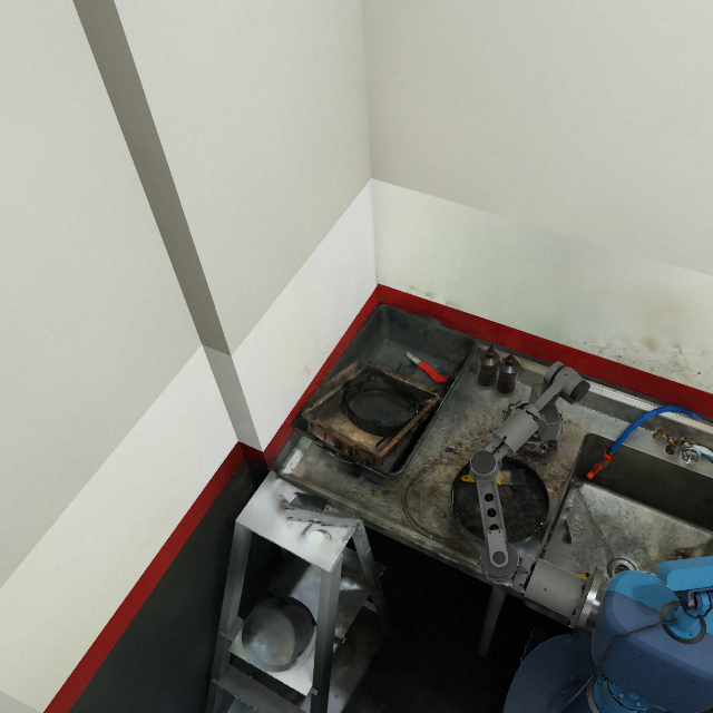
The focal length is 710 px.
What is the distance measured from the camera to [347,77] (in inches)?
66.71

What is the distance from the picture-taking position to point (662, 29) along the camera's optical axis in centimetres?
136.4

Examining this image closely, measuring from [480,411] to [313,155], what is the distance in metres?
1.00

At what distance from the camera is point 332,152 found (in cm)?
175.9

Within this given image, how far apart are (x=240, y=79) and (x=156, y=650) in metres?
1.57

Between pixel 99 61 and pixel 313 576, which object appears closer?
pixel 99 61

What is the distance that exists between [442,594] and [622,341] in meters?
1.26

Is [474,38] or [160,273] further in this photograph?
[474,38]

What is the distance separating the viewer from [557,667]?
2289mm

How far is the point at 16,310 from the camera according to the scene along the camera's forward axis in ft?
3.78

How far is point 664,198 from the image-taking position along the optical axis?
162.6 centimetres

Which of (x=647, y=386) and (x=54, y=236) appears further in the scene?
(x=647, y=386)

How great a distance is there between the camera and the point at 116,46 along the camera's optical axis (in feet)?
3.52

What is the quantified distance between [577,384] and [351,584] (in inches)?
40.24

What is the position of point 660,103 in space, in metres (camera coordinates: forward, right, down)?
(1.470, 0.629, -0.525)

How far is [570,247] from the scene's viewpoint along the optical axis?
186.2 centimetres

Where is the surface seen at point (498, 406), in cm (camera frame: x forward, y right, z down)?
(226.2, 45.3, 15.8)
